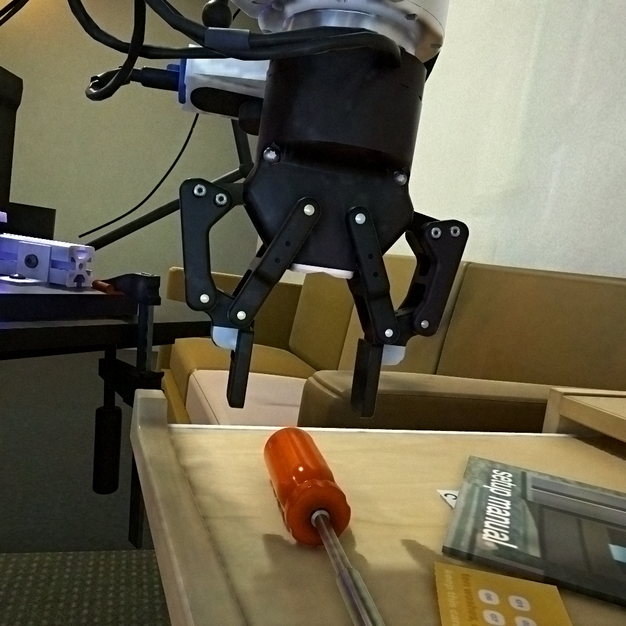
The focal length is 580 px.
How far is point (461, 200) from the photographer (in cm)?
172.0

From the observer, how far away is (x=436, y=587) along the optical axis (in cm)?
24.4

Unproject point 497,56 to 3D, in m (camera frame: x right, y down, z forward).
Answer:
(0.514, -0.712, 1.618)

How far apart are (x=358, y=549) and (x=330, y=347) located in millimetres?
1789

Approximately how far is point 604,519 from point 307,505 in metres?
0.19

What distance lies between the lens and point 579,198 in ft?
4.20

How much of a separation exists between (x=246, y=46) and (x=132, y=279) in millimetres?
368

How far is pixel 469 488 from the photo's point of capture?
0.35 metres

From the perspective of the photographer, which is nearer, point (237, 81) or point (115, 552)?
point (237, 81)

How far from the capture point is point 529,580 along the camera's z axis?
0.26m

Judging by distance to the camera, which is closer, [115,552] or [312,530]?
[312,530]

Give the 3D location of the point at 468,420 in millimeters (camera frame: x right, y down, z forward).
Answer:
(173, 120, 647)

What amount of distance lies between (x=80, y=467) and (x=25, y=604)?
0.75 metres

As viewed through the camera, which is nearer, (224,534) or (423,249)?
(224,534)

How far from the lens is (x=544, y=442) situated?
499mm

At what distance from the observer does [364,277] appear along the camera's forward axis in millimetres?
275

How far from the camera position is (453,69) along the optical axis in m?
1.83
